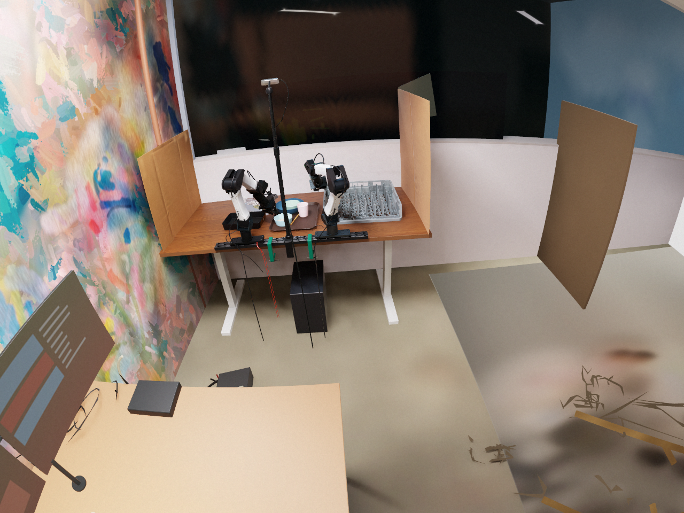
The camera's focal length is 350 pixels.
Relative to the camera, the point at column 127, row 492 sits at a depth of 0.74 m.
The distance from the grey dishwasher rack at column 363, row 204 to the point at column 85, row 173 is 1.73 m.
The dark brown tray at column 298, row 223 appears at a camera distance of 2.21 m.
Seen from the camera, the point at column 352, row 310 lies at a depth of 2.62 m.
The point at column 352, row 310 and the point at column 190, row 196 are 1.50 m apart.
